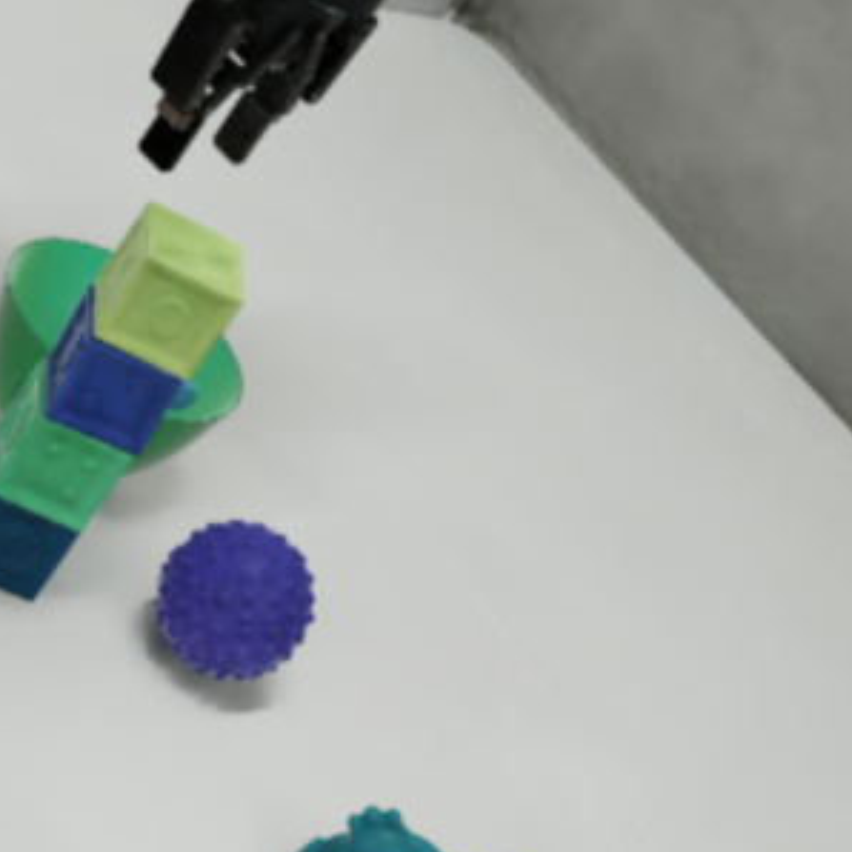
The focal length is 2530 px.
How wide does the hand have to open to take the purple ball?
It measures about 0.08 metres.
What's the distance to the lime green block at pixel <147, 281> from the camera position?
The lime green block at pixel <147, 281> sits about 1.21 metres away.
What's the 3D distance the lime green block at pixel <147, 281> to the green cube at pixel <58, 458>?
Approximately 0.11 metres.
